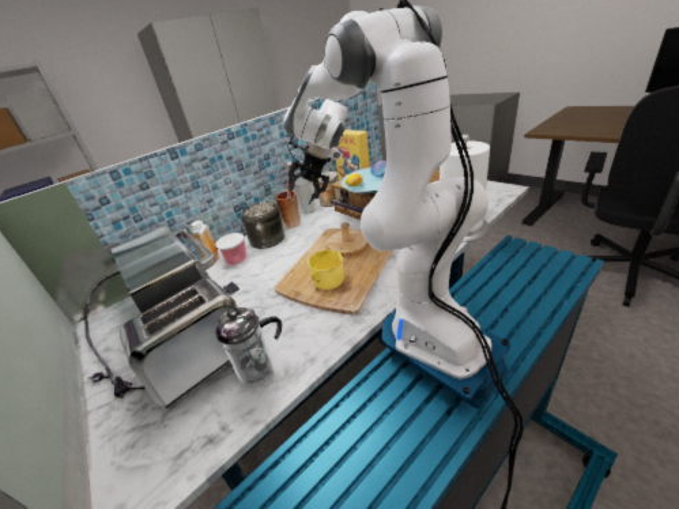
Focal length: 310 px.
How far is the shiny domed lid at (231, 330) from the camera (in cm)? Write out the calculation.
Actual span ≈ 9.8 cm
Edge pixels: (220, 342), (253, 309)
Span in pixels = sqrt((253 - 220)^2 + (342 - 309)^2) = 47 px
Distance from the camera = focal length * actual span / span in pixels = 310 * 9.8 / 47 = 64.6 cm
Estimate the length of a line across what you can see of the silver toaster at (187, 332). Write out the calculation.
Actual span ≈ 22.7 cm
Edge pixels: (164, 299), (216, 372)
Span in pixels = sqrt((216 - 164)^2 + (372 - 299)^2) = 90 px
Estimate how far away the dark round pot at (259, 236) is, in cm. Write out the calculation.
Actual span ≈ 15.5 cm
Edge pixels: (245, 230), (282, 221)
Span in pixels = sqrt((282 - 245)^2 + (230 - 221)^2) = 38 px
Distance from the camera = focal length * actual span / span in pixels = 310 * 15.5 / 38 = 126.4 cm
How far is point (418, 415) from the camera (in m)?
0.68
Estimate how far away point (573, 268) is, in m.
0.95
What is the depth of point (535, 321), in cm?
82.2
